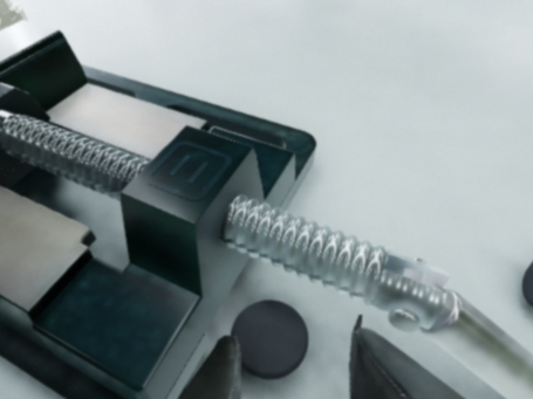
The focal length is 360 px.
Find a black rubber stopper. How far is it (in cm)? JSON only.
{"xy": [281, 338], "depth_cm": 8.6}
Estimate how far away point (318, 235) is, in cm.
7.6
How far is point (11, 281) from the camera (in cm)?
8.3
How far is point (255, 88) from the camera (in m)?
0.180
